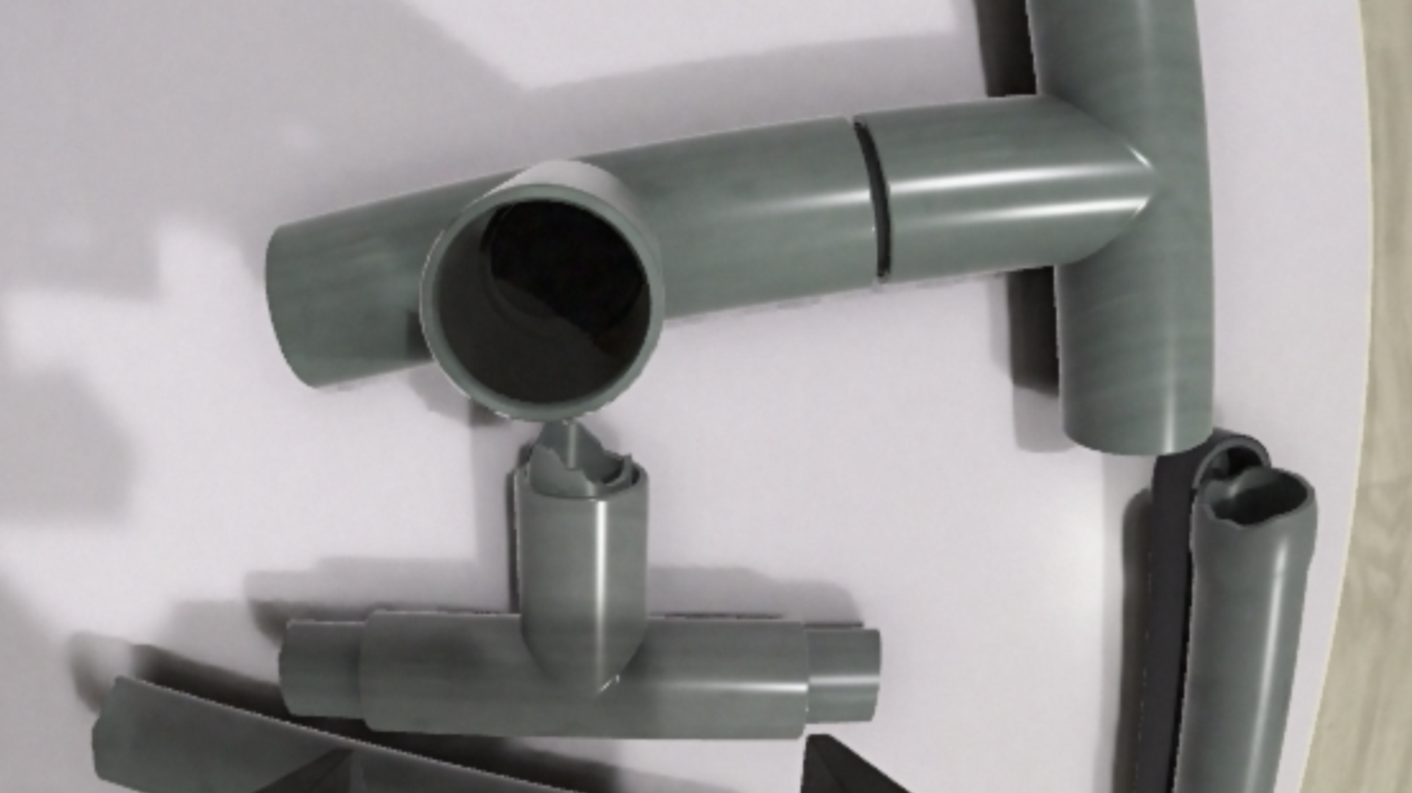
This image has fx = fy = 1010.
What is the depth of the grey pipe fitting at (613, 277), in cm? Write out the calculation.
Physical span ≈ 10.1 cm
Edges: (281, 349), (874, 222)
Span in pixels = √((874 - 281)² + (349 - 222)²) = 606 px
Distance = focal length × physical span / span in pixels = 1010 × 10.1 / 606 = 16.8 cm
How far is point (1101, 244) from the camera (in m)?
0.159
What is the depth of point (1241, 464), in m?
0.198
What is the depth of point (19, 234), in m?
0.184
